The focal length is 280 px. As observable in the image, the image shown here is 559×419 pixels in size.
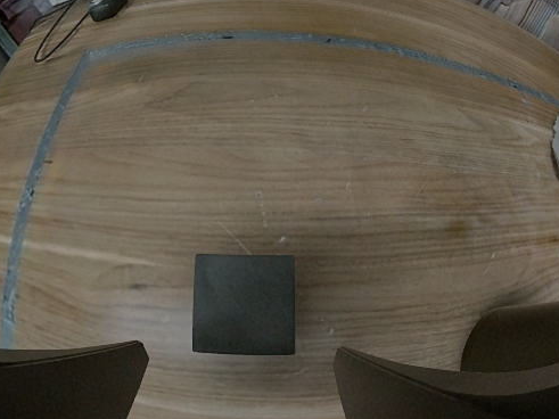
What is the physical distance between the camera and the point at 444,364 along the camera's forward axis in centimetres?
17.0

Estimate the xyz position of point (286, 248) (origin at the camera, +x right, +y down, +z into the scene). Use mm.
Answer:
(5, 28, 193)

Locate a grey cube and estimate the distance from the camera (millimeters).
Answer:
(240, 306), 130 millimeters

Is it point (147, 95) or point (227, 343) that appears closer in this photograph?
point (227, 343)

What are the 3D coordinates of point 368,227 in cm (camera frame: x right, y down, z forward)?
(6.7, 1.3, 20.2)

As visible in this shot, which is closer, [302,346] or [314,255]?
[302,346]

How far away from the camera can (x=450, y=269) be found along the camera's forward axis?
0.195m

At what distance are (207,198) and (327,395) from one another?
0.551 feet

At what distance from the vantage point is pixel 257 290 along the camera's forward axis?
0.134 meters

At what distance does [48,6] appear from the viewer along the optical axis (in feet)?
1.104

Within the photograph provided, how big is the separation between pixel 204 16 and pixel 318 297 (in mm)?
334

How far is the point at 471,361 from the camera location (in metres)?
0.154

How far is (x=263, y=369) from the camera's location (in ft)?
0.544

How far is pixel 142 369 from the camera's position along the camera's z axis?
83 millimetres

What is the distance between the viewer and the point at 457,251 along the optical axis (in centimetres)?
20.0

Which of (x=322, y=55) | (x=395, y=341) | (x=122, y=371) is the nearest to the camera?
(x=122, y=371)

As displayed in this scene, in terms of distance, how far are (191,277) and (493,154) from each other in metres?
0.318

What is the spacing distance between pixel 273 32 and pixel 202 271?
268 millimetres
